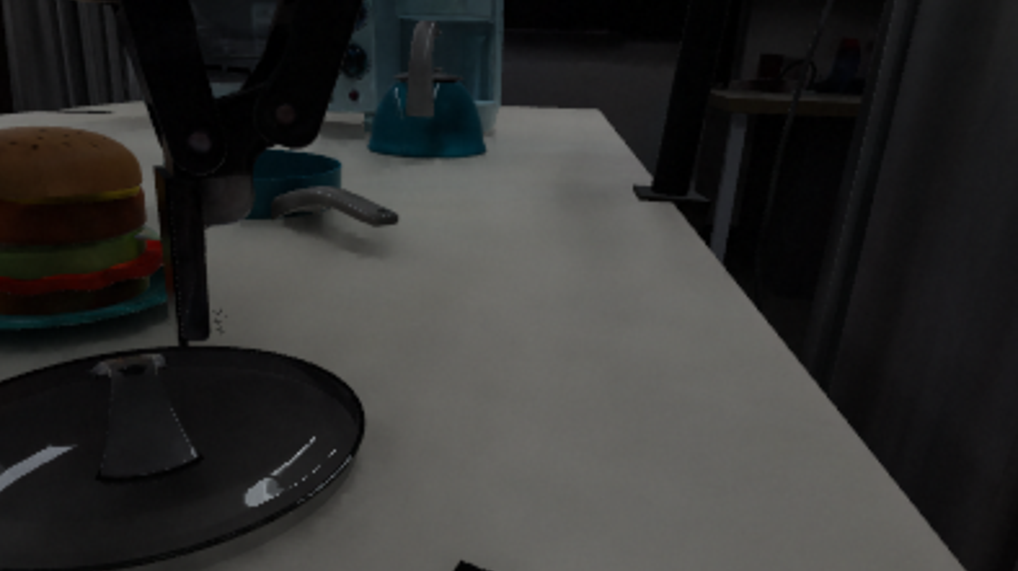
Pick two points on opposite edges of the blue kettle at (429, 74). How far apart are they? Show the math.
True size ≈ 13.1 cm
Edges: (425, 157), (433, 20)
Size in pixels = √((433 - 425)² + (157 - 20)²) = 137 px
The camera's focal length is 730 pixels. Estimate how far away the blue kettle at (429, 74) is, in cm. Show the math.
Distance from the camera = focal length × true size / size in pixels = 730 × 13.1 / 137 = 69.8 cm
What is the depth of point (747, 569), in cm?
14.9
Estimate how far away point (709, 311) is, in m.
0.30
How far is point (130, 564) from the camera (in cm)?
13.5
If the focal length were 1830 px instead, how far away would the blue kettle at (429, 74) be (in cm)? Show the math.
Distance from the camera = focal length × true size / size in pixels = 1830 × 13.1 / 137 = 175.0 cm
